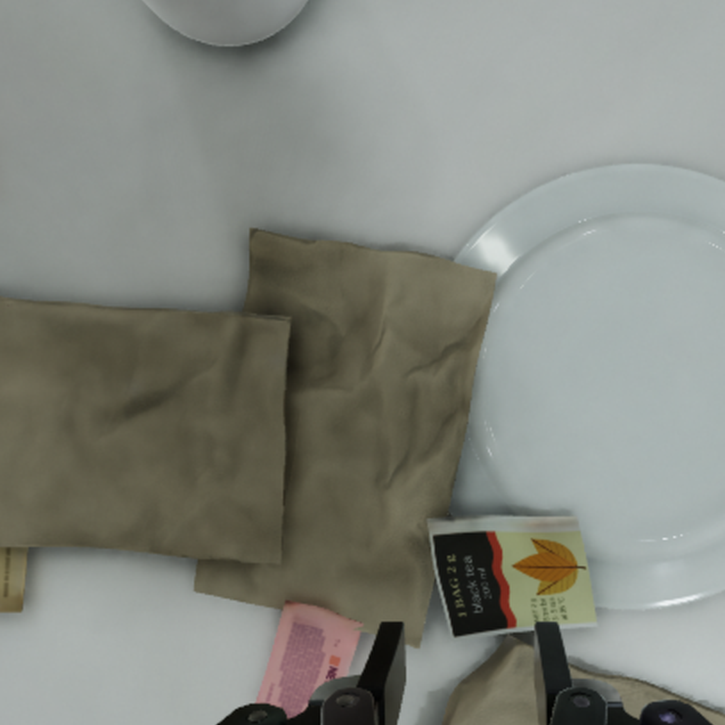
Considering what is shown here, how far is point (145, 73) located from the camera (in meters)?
0.303

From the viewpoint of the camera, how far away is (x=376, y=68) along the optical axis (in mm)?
280

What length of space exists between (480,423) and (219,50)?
0.644 feet

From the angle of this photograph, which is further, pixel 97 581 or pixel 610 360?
pixel 97 581

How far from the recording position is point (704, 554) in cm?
20.8

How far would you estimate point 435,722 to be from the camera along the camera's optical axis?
9.09 inches

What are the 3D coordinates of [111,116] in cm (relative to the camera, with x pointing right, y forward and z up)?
(-10.1, 30.4, 10.0)

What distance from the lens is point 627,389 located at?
219 mm

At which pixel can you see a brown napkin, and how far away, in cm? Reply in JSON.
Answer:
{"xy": [344, 478], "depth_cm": 24.7}

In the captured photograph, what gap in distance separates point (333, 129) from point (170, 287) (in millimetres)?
99

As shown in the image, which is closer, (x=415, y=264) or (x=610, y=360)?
(x=610, y=360)

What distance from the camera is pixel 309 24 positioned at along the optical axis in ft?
0.950

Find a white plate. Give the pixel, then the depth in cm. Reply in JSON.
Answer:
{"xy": [595, 367], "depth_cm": 22.3}

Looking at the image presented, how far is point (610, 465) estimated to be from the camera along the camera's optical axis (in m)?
0.216

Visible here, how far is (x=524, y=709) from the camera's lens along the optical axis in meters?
0.216

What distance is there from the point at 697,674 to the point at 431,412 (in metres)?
0.163

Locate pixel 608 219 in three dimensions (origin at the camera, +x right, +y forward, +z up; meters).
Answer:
(0.102, 0.235, 0.057)

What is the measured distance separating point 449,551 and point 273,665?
0.315 feet
